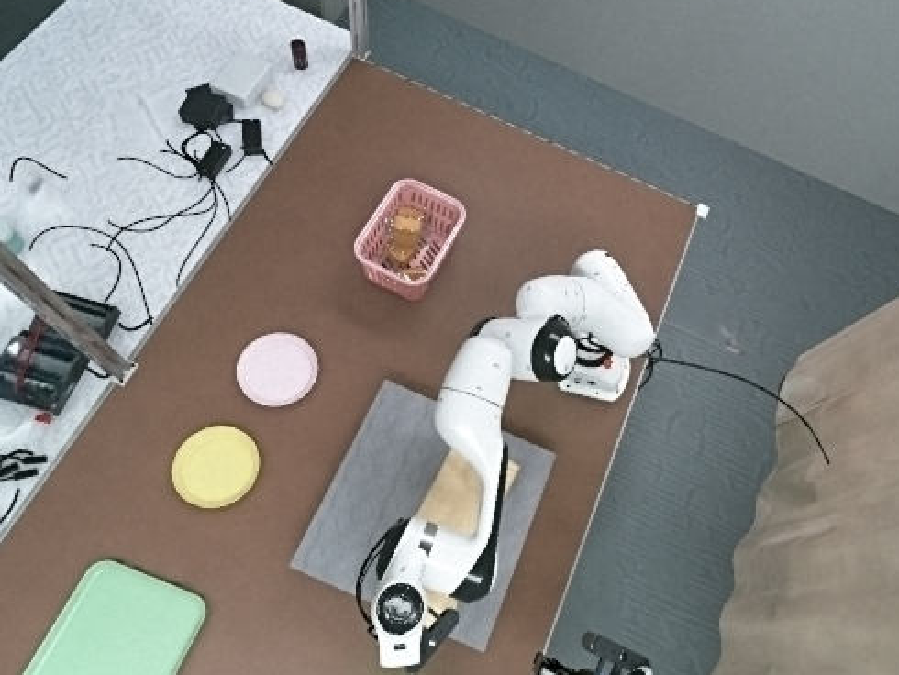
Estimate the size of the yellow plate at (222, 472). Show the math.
Actual size: about 18.7 cm
Opposite edges: (172, 466), (258, 466)
Size in the image = 258 - 172 = 86 px
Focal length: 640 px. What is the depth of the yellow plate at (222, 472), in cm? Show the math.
Distance = focal length * actual size / size in the image = 640 * 18.7 / 86 = 139.2 cm
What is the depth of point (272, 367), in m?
1.588
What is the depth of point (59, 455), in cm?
145.4
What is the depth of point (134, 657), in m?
1.311
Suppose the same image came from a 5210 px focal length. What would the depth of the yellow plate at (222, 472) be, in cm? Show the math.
Distance = focal length * actual size / size in the image = 5210 * 18.7 / 86 = 1132.9 cm
